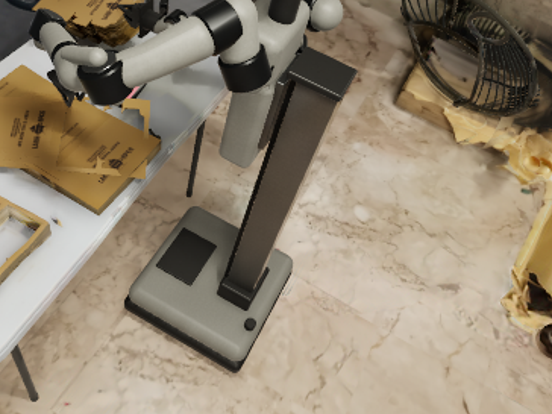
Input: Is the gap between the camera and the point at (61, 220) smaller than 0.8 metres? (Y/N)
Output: N.
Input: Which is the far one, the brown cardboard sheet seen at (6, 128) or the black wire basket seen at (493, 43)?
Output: The black wire basket.
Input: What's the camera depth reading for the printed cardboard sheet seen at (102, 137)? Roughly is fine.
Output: 1.5 metres.
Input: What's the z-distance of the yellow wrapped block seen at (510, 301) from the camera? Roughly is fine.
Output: 2.4 metres.
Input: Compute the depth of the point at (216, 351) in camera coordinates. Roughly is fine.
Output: 1.9 metres.
